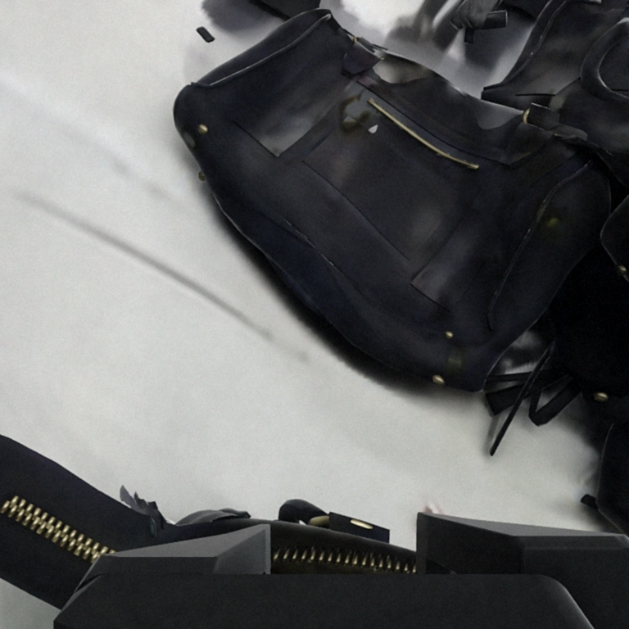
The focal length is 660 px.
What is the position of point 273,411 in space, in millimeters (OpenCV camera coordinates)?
(-30, 70, 479)

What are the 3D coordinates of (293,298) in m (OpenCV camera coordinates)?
(-0.016, -0.012, 0.509)

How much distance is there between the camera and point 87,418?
45.2 cm

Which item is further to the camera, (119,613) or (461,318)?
(461,318)

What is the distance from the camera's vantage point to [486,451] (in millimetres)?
502

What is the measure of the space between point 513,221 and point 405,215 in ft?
0.277

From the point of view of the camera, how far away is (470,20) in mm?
547

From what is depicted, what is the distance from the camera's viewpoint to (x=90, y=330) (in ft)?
1.545

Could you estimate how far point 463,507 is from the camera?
485 mm

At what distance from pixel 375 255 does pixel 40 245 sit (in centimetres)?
24.6

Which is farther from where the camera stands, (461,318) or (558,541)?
(461,318)

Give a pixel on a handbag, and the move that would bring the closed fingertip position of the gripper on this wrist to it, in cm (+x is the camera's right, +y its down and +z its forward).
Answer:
[353,130], offset (2.4, -20.8, 36.3)

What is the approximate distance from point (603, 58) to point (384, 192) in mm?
211

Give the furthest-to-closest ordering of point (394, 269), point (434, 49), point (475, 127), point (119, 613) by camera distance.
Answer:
point (434, 49), point (475, 127), point (394, 269), point (119, 613)

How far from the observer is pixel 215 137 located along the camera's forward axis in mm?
477

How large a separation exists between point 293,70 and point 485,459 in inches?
13.41

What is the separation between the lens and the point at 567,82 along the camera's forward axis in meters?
0.519

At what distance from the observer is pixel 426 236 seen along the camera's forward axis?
20.27 inches
